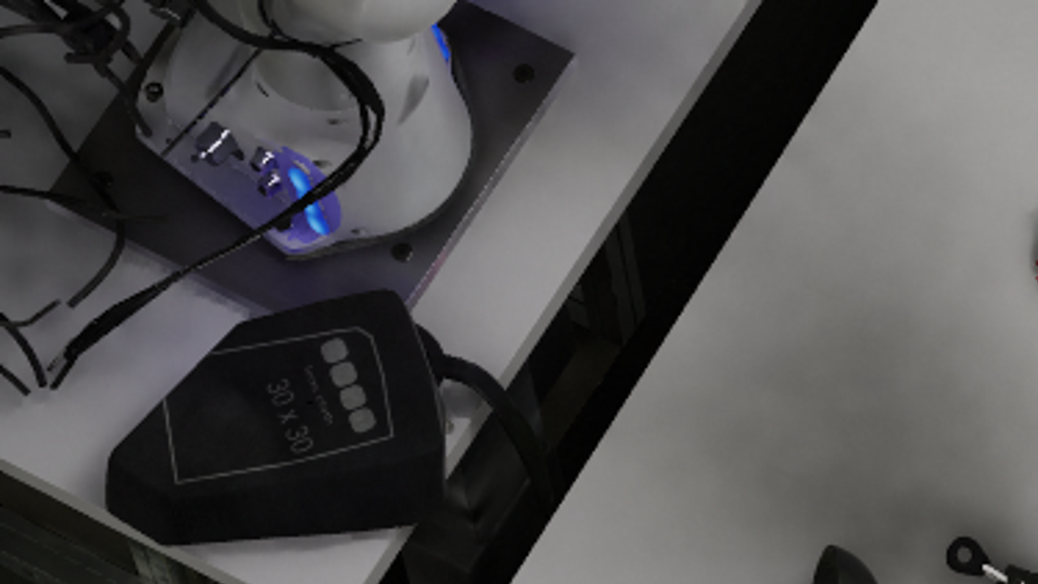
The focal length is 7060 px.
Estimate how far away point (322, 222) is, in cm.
456.6
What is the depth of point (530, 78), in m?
4.65
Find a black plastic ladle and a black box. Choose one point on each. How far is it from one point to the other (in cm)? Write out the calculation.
Black plastic ladle: pixel (840, 574), depth ≈ 441.0 cm
Black box: pixel (264, 469), depth ≈ 446.9 cm
Gap across the image ≈ 37.1 cm
Depth gap = 446.9 − 441.0 = 5.9 cm
Total distance = √(gap across the image² + depth gap²) = √(37.1² + 5.9²) = 37.6 cm
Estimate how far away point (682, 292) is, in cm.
532.3
